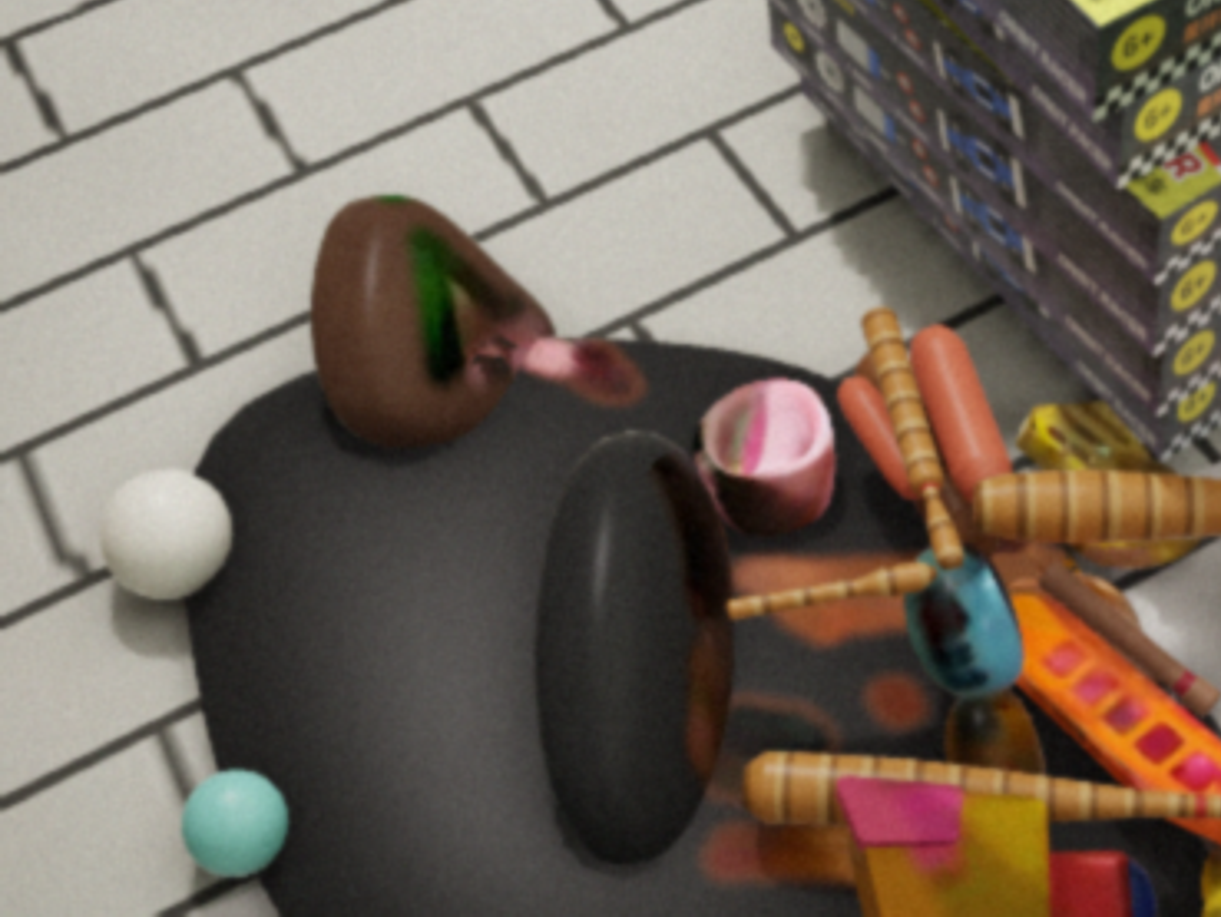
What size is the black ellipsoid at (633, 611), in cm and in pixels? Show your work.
Real span ~ 15.0 cm
Endpoints: (633, 431), (633, 863)
Span in pixels = 863 - 431 = 432 px
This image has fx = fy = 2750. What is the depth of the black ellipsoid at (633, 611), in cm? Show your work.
Depth = focal length * real span / span in pixels = 2750 * 15.0 / 432 = 95.5 cm
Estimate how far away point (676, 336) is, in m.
1.051
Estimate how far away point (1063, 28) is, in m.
0.833
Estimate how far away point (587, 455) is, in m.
0.952
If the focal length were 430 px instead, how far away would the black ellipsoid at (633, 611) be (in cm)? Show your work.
Depth = focal length * real span / span in pixels = 430 * 15.0 / 432 = 14.9 cm
